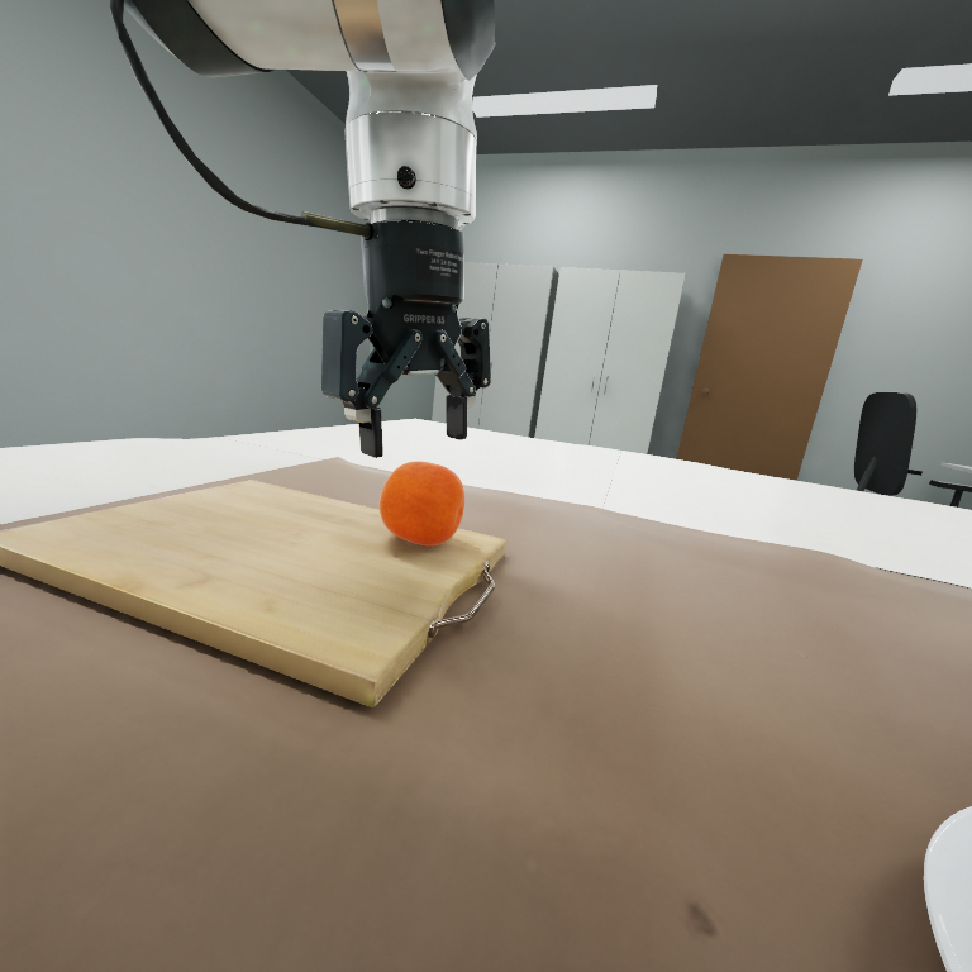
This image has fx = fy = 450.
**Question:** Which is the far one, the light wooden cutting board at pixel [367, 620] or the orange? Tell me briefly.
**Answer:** The orange is deeper.

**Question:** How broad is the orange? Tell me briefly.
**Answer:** It's about 2.9 in across.

